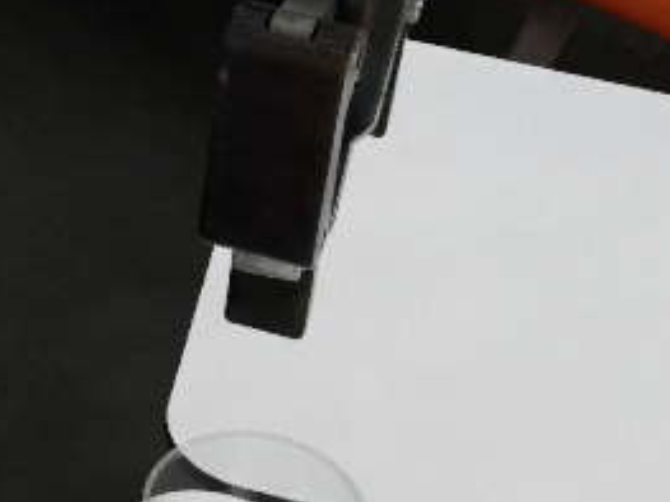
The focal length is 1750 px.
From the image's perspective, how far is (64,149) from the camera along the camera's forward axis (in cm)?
199.7

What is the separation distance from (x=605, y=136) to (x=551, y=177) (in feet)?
0.205

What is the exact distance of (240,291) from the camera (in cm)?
44.3

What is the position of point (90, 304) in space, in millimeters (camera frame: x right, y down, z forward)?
(-251, 55, 1793)

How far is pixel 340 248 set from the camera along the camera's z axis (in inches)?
35.19

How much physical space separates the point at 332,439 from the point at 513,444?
3.36 inches

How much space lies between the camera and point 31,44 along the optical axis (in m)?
2.155

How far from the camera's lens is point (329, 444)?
779mm

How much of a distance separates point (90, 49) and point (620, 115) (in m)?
1.230

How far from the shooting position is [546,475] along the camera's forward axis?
79.1cm

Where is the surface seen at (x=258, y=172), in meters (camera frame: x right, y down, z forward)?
(-0.017, -0.017, 0.387)

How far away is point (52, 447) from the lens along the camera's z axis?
1.623 metres

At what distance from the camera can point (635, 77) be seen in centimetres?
237.0

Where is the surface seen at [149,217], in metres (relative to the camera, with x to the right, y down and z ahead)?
(-0.204, -0.036, 1.926)

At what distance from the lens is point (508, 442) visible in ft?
2.635

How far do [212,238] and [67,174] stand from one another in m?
1.586
